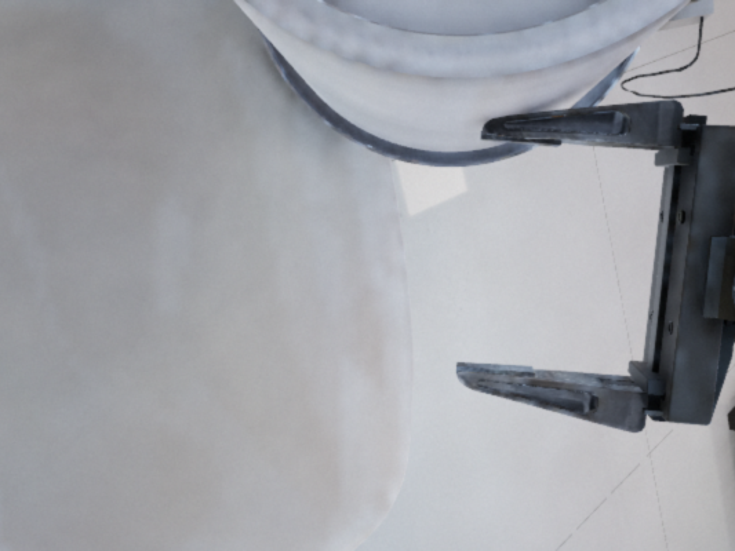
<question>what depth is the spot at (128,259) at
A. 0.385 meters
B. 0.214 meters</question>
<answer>A</answer>
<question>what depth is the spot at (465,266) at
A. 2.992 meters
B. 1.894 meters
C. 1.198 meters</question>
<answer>C</answer>
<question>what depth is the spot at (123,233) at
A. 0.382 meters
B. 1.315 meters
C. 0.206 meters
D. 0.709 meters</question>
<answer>A</answer>
